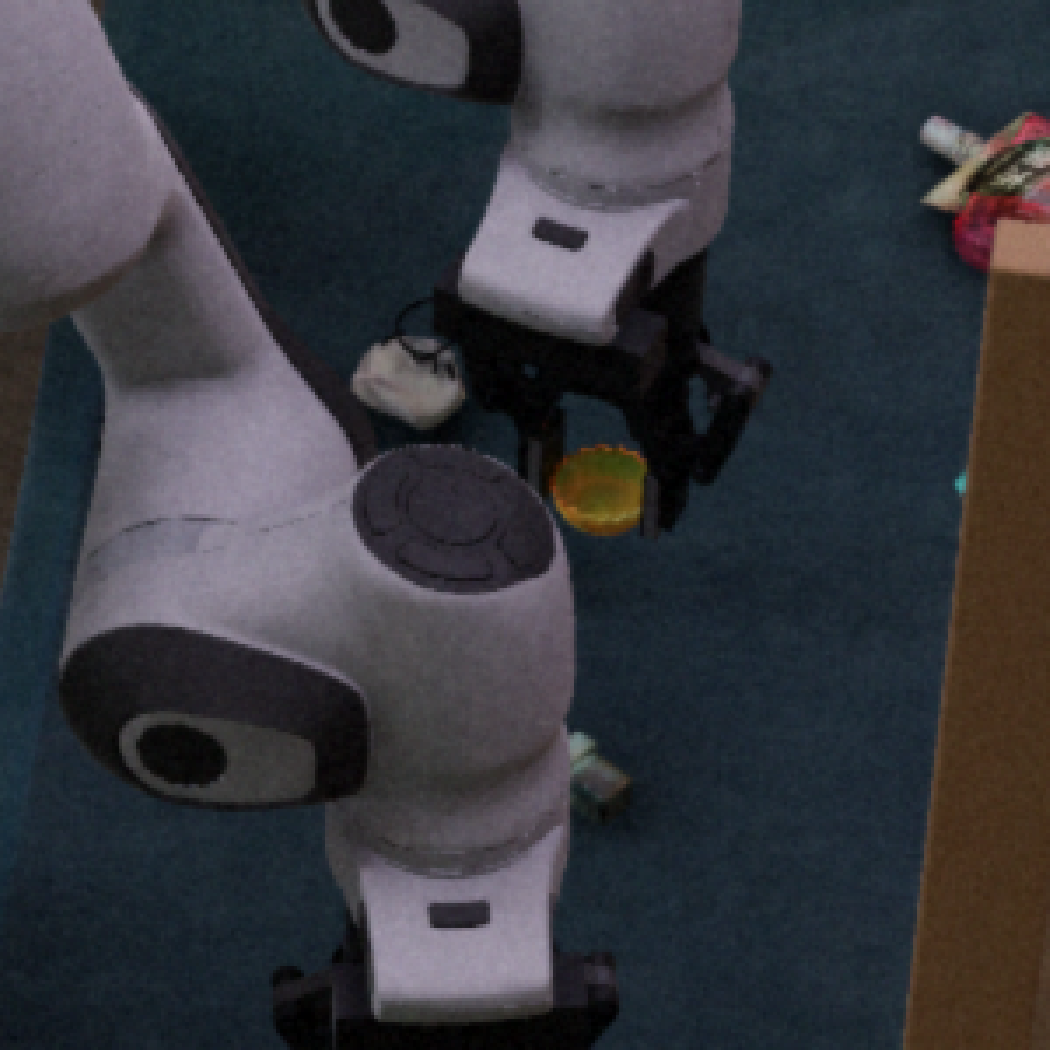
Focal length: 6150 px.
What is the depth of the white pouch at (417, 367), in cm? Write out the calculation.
Real size: about 4.6 cm
Endpoints: (384, 339), (461, 404)
Apparent size = sqrt((461 - 384)^2 + (404 - 339)^2) = 101 px
Depth = focal length * real size / apparent size = 6150 * 4.6 / 101 = 280.1 cm
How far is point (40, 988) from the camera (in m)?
2.468
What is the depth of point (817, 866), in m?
2.524
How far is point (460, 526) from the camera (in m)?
2.108
